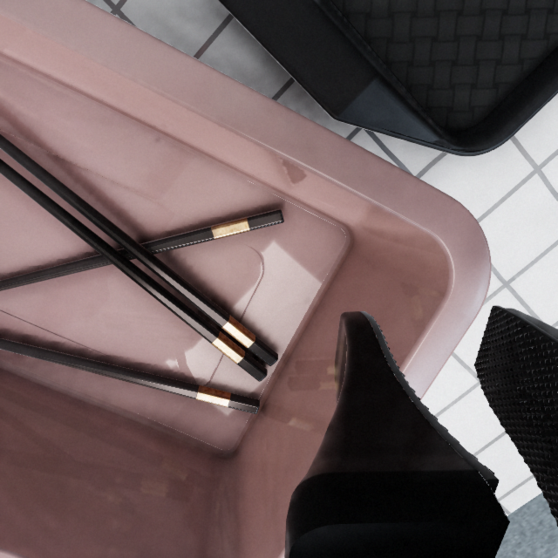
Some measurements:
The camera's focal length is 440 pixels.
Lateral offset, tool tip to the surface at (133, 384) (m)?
0.122 m to the left
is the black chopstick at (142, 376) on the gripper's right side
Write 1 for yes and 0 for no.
0
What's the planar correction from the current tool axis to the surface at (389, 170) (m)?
0.002 m to the left; 0.034 m up
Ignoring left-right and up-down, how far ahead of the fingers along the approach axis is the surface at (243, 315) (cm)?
11.7 cm
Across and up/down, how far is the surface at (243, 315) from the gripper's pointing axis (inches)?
2.2 in to the left; 2.6 in down
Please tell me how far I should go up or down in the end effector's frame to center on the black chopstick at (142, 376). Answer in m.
0.098 m down
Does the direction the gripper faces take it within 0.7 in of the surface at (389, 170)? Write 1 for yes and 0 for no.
0
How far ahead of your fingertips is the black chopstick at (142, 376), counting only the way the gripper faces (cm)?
10.6 cm
